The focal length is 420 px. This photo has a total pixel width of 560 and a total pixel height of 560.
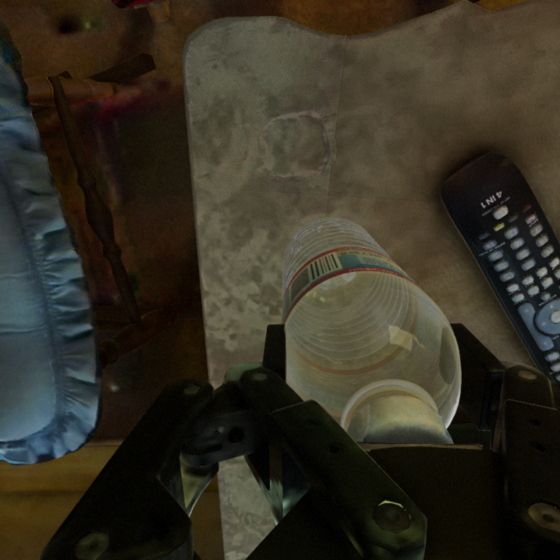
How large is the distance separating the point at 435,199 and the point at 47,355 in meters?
0.410

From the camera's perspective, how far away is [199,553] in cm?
74.5

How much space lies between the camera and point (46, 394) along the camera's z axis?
1.498 feet

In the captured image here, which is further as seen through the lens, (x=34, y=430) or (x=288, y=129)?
(x=34, y=430)

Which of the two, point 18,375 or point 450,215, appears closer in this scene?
point 450,215

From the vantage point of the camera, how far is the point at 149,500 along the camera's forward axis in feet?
0.256

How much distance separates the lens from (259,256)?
0.977ft

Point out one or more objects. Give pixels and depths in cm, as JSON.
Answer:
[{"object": "wooden chair", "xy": [59, 88], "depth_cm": 57.1}]

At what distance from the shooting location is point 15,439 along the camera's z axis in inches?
18.60

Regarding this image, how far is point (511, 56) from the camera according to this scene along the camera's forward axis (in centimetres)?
25.7

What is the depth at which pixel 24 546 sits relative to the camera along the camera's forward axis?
76.6 cm

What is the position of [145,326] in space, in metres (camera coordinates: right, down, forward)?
(-0.210, 0.072, 0.660)

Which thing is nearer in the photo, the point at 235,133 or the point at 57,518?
the point at 235,133

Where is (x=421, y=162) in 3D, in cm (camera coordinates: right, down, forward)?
(9.3, -7.7, 27.7)

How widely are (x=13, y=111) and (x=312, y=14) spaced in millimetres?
575

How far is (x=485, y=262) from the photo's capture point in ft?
0.894

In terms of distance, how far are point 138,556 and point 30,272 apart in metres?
0.426

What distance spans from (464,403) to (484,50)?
0.729 feet
